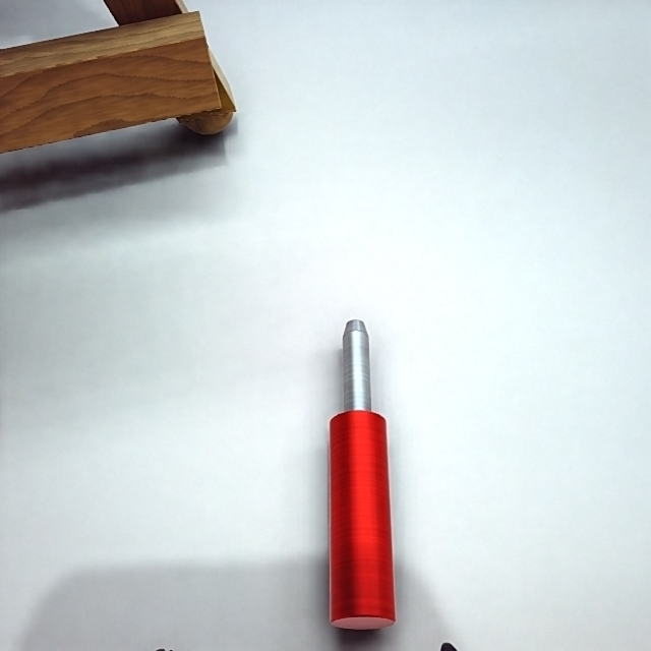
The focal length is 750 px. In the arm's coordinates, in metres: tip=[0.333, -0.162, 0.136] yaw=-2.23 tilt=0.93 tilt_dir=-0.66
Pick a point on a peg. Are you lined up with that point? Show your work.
Peg: pixel (350, 429)
Spot straight below the gripper: below the picture
Error right in the picture ~ 0.007 m
Error up in the picture ~ 0.050 m
Picture right, in the arm's axes = (cos(yaw), sin(yaw)) = (cos(-2.23), sin(-2.23)) = (-0.612, -0.790)
Picture up, in the arm's axes = (-sin(yaw), cos(yaw)) = (0.790, -0.612)
Move = error right * picture right + error up * picture up = 0.007 * (-0.612, -0.790) + 0.050 * (0.790, -0.612) = (0.035, -0.036) m
New position = tip + move = (0.333, -0.162) + (0.035, -0.036) = (0.368, -0.198) m
Length of the move = sqrt(0.035**2 + (-0.036)**2) = 0.050 m
Lined up (within 0.02 m)? 0.050 >= 0.02, so no
